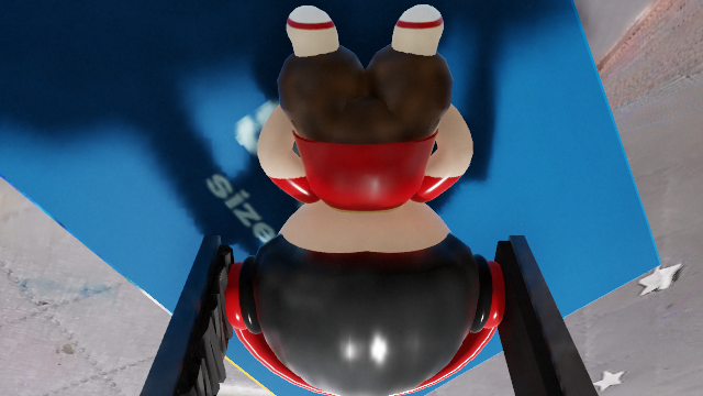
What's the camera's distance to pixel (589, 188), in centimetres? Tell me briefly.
Depth: 18.5 cm.
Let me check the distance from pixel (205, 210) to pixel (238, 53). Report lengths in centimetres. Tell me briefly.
Best guess: 4.5 cm.
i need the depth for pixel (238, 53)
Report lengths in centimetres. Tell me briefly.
13.6 cm or so.
